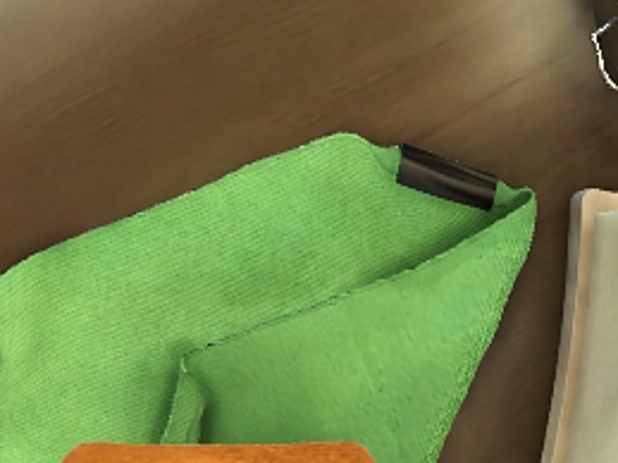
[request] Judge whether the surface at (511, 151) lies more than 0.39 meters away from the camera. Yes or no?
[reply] No
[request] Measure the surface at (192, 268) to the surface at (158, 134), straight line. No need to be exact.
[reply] 0.05 meters
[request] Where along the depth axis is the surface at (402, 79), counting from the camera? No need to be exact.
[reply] 0.21 meters
